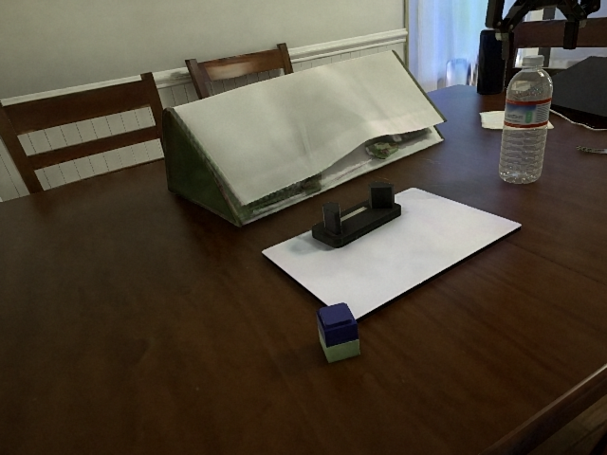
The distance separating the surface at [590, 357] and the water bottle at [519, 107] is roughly 40.9 cm.
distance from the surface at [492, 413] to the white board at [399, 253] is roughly 23.9 cm
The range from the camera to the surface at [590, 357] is 36.7 cm.
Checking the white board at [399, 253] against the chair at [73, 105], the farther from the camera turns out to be the chair.
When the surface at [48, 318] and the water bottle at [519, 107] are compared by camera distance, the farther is the water bottle at [519, 107].
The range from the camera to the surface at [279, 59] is 168.6 cm.
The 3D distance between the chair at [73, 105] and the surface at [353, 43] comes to 119.9 cm.
